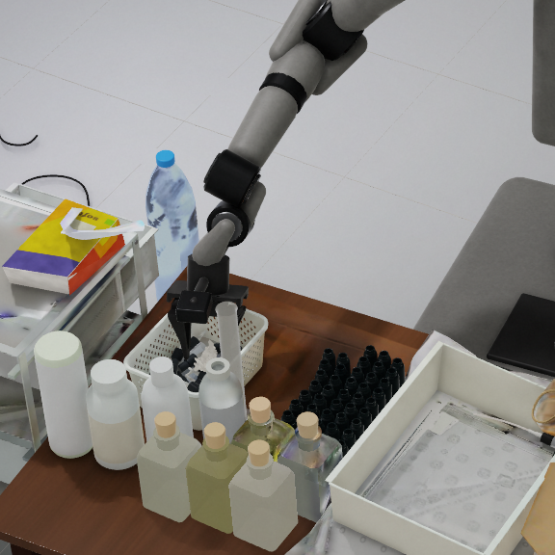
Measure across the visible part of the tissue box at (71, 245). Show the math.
Physical span ≈ 10.0 cm
Endpoints: (47, 218), (94, 272)
Apparent span = sqrt((94 - 47)^2 + (272 - 218)^2) = 72 px
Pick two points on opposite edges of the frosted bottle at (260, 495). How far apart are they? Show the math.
Physical span ≈ 8.6 cm
Endpoints: (229, 498), (295, 493)
Apparent span = sqrt((295 - 229)^2 + (498 - 493)^2) = 66 px
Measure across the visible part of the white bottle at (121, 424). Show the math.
Physical span ≈ 6.7 cm
Endpoints: (90, 428), (141, 422)
Apparent span = sqrt((141 - 90)^2 + (428 - 422)^2) = 51 px
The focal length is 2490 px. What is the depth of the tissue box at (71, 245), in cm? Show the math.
Depth = focal length * physical span / apparent span = 2490 * 10.0 / 72 = 345.8 cm
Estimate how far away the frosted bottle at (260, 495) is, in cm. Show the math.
Depth = focal length * physical span / apparent span = 2490 * 8.6 / 66 = 324.5 cm
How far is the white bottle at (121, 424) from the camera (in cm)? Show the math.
Depth = focal length * physical span / apparent span = 2490 * 6.7 / 51 = 327.1 cm
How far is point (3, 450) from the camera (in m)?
3.468
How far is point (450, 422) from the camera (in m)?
3.334
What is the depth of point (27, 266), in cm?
332.3
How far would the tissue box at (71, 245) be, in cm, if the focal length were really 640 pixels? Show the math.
Depth = focal length * physical span / apparent span = 640 * 10.0 / 72 = 88.9 cm
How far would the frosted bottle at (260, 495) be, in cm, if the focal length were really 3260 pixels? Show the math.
Depth = focal length * physical span / apparent span = 3260 * 8.6 / 66 = 424.8 cm
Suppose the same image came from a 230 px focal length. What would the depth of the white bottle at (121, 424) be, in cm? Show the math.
Depth = focal length * physical span / apparent span = 230 * 6.7 / 51 = 30.2 cm
